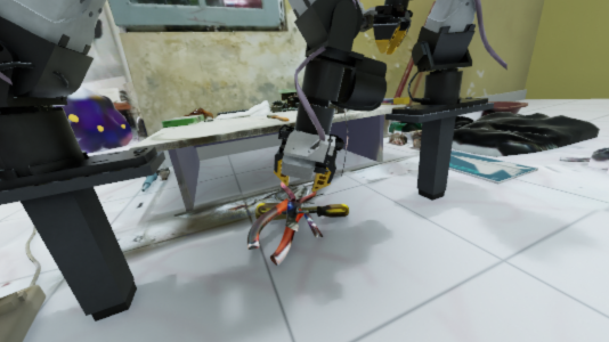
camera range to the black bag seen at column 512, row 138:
70.0 centimetres.
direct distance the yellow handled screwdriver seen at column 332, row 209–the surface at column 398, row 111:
23.4 centimetres.
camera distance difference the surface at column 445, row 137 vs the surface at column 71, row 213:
21.1 centimetres.
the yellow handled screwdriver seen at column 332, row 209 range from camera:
44.1 centimetres.
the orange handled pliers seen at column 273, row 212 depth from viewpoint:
41.6 centimetres.
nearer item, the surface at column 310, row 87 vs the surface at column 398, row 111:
The surface at column 310, row 87.
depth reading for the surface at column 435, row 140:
45.2 centimetres.
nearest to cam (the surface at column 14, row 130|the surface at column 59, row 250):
The surface at column 14, row 130.
